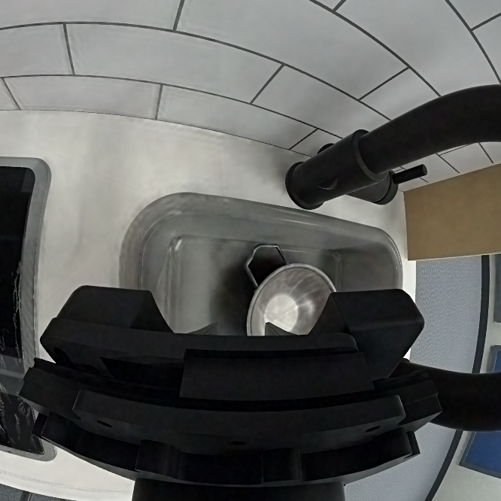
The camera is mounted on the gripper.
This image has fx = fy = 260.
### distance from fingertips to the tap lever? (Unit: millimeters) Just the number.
148

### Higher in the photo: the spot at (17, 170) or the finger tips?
the spot at (17, 170)

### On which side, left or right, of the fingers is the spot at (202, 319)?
left

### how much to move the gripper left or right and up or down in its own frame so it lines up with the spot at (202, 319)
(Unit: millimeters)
left by 34, then down by 37

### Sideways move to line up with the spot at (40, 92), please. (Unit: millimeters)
left by 120

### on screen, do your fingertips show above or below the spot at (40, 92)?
below

